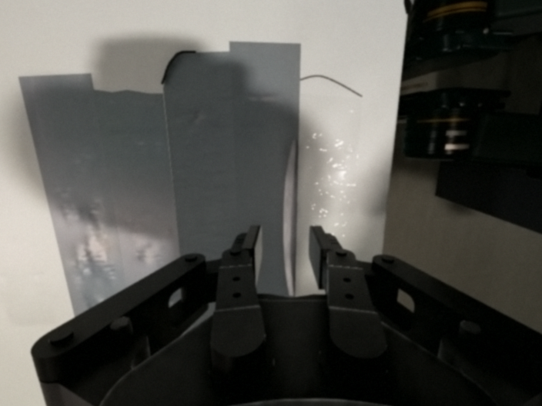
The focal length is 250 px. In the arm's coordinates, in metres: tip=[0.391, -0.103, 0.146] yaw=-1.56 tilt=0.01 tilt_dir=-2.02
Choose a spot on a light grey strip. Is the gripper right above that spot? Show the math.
Light grey strip: at (290, 188)
Spot straight below the gripper: (283, 217)
Gap right in the image ≈ 0.005 m
Gap up in the image ≈ 0.025 m
Image right, in the arm's axes = (cos(yaw), sin(yaw)) = (cos(-1.56), sin(-1.56)) = (0.011, -1.000)
Image up, in the arm's axes = (-sin(yaw), cos(yaw)) = (1.000, 0.011)
Move = gap right × image right + gap up × image up = 0.005 × (0.011, -1.000) + 0.025 × (1.000, 0.011) = (0.025, -0.005) m
Goal = tip + move = (0.391, -0.103) + (0.025, -0.005) = (0.416, -0.108) m
Distance to move = √(0.025² + (-0.005)²) = 0.025 m
Lined up (within 0.02 m)? 0.025 ≥ 0.02, so no
